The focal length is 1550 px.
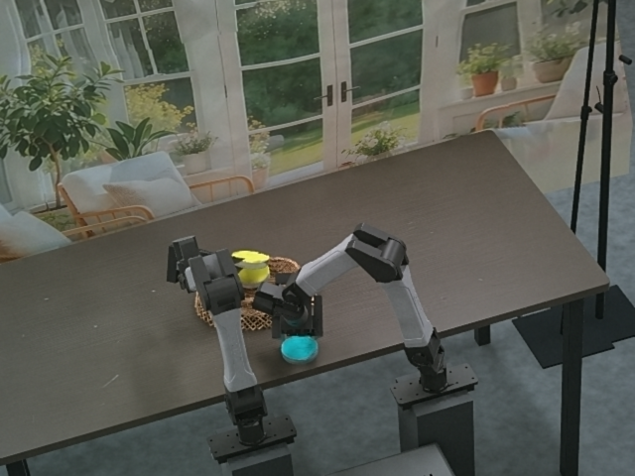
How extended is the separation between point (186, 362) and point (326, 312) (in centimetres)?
37.7

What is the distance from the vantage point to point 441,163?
14.213 feet

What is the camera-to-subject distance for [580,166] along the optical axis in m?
4.459

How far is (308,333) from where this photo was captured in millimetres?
3685

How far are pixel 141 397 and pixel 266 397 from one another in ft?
3.517

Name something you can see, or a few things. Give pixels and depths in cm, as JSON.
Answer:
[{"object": "round blue container", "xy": [305, 345], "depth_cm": 374.8}, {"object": "round yellow container", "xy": [256, 263], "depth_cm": 381.3}]

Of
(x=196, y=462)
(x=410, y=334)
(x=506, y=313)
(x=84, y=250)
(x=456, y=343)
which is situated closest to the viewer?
(x=410, y=334)

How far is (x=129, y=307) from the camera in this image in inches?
155.25

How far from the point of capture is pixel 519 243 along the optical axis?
402.3cm

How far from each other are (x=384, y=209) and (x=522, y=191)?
37.9 cm

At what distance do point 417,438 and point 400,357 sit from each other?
120.0 centimetres

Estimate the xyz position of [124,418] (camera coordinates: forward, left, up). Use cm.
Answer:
(362.5, 45.3, -42.5)

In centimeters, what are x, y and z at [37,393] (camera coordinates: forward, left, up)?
(371.9, 67.5, -37.4)

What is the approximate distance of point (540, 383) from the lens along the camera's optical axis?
466.5 cm

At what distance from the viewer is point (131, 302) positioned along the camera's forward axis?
3.958 meters

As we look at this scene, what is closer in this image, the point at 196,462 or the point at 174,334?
the point at 174,334

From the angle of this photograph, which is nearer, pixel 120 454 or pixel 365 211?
pixel 365 211

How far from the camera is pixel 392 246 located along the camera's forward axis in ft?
11.175
